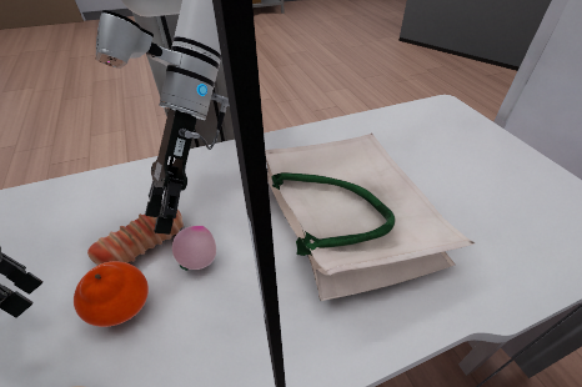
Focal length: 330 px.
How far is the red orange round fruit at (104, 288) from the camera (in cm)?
41.9
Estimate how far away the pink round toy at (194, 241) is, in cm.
48.0
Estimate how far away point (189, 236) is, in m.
0.48
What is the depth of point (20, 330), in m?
0.44
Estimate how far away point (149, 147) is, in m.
1.97
